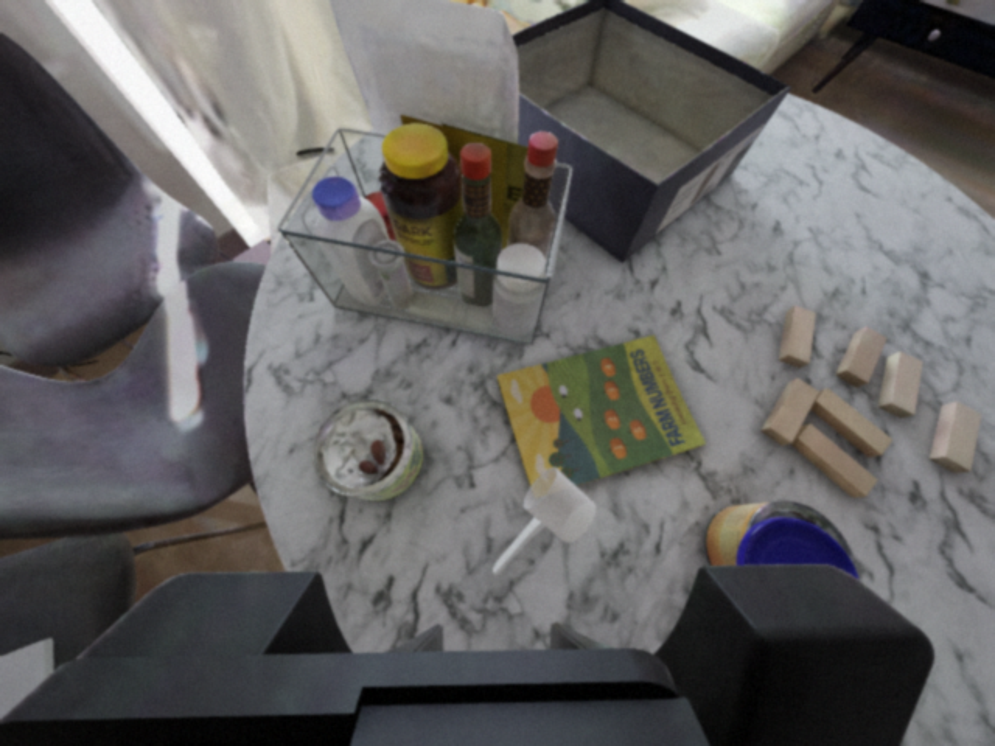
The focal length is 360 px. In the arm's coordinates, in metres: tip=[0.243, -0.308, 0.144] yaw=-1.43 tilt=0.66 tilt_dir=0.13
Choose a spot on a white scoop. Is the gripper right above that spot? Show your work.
White scoop: at (579, 513)
Where the gripper would land: (491, 572)
Gap right in the image ~ 0.074 m
Gap up in the image ~ 0.048 m
Image right, in the arm's axes = (cos(yaw), sin(yaw)) = (cos(-1.43), sin(-1.43)) = (0.140, -0.990)
Image up, in the arm's axes = (-sin(yaw), cos(yaw)) = (0.990, 0.140)
Move = gap right * image right + gap up * image up = 0.074 * (0.140, -0.990) + 0.048 * (0.990, 0.140) = (0.058, -0.067) m
Target = tip + move = (0.243, -0.308) + (0.058, -0.067) = (0.301, -0.375) m
Distance to move = sqrt(0.058**2 + (-0.067)**2) = 0.089 m
Lined up (within 0.02 m)? 0.089 >= 0.02, so no
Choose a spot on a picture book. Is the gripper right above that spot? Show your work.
Picture book: at (582, 435)
Where the gripper would land: (491, 572)
Gap right in the image ~ 0.095 m
Gap up in the image ~ 0.124 m
Image right, in the arm's axes = (cos(yaw), sin(yaw)) = (cos(-1.43), sin(-1.43)) = (0.140, -0.990)
Image up, in the arm's axes = (-sin(yaw), cos(yaw)) = (0.990, 0.140)
Move = gap right * image right + gap up * image up = 0.095 * (0.140, -0.990) + 0.124 * (0.990, 0.140) = (0.136, -0.077) m
Target = tip + move = (0.243, -0.308) + (0.136, -0.077) = (0.379, -0.385) m
Distance to move = sqrt(0.136**2 + (-0.077)**2) = 0.156 m
Lined up (within 0.02 m)? 0.156 >= 0.02, so no
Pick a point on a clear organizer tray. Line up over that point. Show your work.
Clear organizer tray: at (454, 305)
Where the gripper would land: (491, 572)
Gap right in the image ~ -0.037 m
Gap up in the image ~ 0.251 m
Image right, in the arm's axes = (cos(yaw), sin(yaw)) = (cos(-1.43), sin(-1.43)) = (0.140, -0.990)
Image up, in the arm's axes = (-sin(yaw), cos(yaw)) = (0.990, 0.140)
Move = gap right * image right + gap up * image up = -0.037 * (0.140, -0.990) + 0.251 * (0.990, 0.140) = (0.243, 0.072) m
Target = tip + move = (0.243, -0.308) + (0.243, 0.072) = (0.486, -0.236) m
Distance to move = sqrt(0.243**2 + 0.072**2) = 0.253 m
Lined up to begin with (within 0.02 m)? 0.253 >= 0.02, so no
